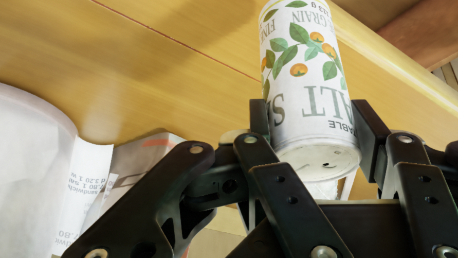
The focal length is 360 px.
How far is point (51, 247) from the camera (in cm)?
34.1
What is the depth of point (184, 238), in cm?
11.1
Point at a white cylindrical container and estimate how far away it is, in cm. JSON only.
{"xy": [309, 53], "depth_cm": 16.2}
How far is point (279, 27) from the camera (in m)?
0.18
